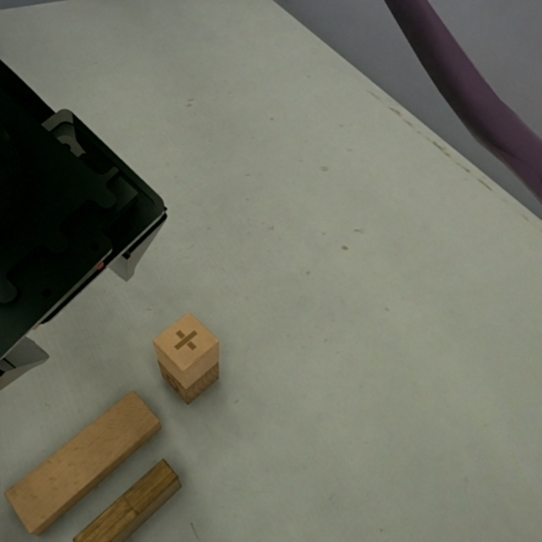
**Quick one: depth of pixel (437, 48)?**
approx. 83 millimeters

**At what distance from the camera does pixel (64, 85) appear?**
approx. 520 millimeters

**distance from camera to the long rectangular wood block located at (54, 499)?**
approx. 255 millimeters

**Which would the camera see as farther away: pixel (156, 41) or the flat dark brown wooden brick located at (160, 492)?**
pixel (156, 41)

**does pixel (397, 323) sit further than 200 millimeters away from the lens
Write 1 for yes and 0 for no.**
1

